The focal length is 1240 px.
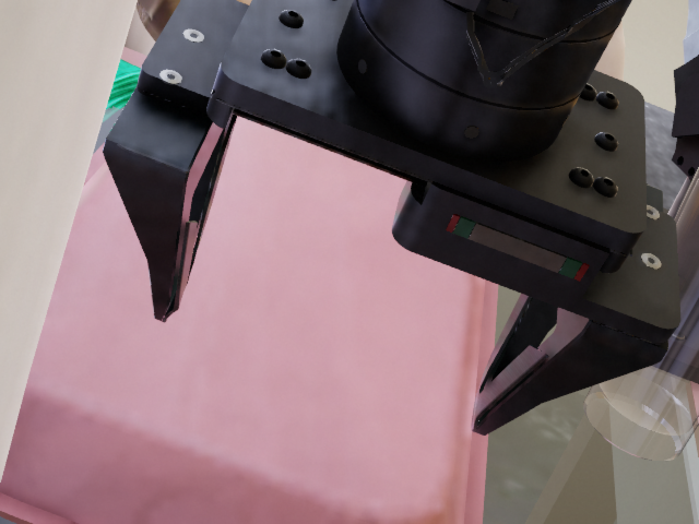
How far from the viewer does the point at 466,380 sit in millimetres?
559

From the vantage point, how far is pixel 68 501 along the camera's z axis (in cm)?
43.2

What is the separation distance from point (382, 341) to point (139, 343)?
11.5 centimetres

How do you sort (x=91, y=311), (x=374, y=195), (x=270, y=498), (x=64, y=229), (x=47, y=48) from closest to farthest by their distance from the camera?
(x=47, y=48), (x=64, y=229), (x=270, y=498), (x=91, y=311), (x=374, y=195)

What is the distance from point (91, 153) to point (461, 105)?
11.2 centimetres

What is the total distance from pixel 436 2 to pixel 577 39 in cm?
3.1

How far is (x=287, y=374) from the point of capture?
49.2 cm

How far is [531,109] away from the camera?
0.887 ft

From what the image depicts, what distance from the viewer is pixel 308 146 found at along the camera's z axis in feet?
2.28

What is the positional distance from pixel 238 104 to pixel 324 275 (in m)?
0.30

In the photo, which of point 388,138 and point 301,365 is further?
point 301,365

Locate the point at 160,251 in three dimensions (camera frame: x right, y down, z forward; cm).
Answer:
(-4.8, -0.3, 31.7)

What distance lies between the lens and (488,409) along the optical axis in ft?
1.14

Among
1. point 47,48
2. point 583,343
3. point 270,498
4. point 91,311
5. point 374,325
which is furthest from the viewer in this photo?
point 374,325

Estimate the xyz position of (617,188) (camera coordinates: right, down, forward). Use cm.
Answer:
(6.1, -1.7, 28.5)

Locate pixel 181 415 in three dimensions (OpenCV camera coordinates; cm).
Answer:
(-6.0, 5.5, 44.6)

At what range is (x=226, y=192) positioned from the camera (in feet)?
2.01

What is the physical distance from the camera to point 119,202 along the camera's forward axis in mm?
565

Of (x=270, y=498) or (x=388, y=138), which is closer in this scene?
(x=388, y=138)

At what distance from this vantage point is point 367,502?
0.44 metres

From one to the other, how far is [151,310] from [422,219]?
238mm

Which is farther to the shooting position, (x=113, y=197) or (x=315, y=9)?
(x=113, y=197)

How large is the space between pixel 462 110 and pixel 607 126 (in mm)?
55
